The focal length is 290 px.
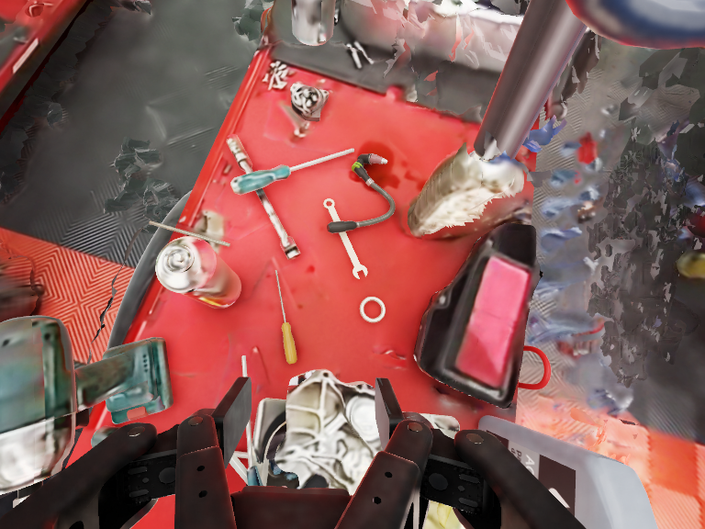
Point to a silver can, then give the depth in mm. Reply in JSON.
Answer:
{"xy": [193, 264], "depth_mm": 293}

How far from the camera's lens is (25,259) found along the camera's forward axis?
0.86m

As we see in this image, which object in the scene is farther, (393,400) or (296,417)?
(296,417)

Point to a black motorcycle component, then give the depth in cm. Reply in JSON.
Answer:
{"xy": [468, 352], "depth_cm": 44.3}

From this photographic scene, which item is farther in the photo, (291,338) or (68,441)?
(291,338)

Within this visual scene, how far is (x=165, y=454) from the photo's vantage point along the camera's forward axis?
3.62 inches

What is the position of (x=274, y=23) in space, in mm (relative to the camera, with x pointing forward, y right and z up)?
(561, -163, 472)

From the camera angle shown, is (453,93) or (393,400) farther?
(453,93)

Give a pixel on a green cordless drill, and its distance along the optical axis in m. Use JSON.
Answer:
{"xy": [39, 369], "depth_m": 0.206}

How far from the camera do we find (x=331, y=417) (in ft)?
1.12

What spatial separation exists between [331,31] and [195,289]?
1.016ft

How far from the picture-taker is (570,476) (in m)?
0.30

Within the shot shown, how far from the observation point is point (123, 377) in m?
0.32

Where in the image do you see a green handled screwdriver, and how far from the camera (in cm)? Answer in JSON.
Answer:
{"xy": [237, 186], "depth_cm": 44.3}

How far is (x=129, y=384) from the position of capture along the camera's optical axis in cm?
32.9

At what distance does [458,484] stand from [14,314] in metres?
1.27

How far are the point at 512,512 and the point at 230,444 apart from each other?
99 mm

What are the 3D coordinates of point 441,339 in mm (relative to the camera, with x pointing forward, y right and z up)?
(453, 123, -111)

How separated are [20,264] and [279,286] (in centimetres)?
103.3

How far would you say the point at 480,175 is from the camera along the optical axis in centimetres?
36.4

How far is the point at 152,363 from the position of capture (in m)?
0.36
